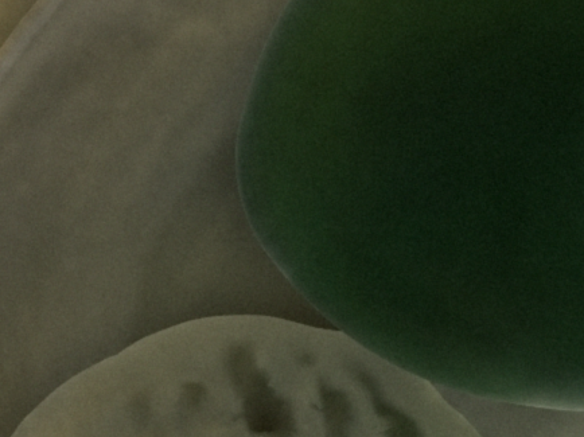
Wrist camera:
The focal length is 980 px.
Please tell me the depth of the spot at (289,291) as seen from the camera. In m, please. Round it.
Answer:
0.14
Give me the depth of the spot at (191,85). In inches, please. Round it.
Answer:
5
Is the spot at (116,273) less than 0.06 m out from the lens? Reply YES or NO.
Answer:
NO
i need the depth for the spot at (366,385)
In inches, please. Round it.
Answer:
4
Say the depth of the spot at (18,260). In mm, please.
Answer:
125
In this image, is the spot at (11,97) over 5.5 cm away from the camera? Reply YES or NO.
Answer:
YES
